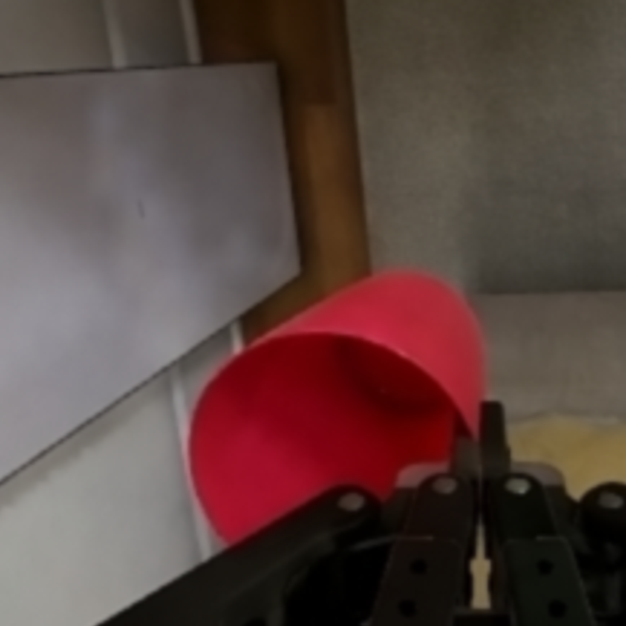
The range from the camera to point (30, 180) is 692 mm.
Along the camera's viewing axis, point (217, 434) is 206 mm out.
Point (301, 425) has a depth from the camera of 241 mm.
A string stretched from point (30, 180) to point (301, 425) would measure 537 mm.
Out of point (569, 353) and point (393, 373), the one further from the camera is point (569, 353).
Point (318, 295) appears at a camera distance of 1185 mm.
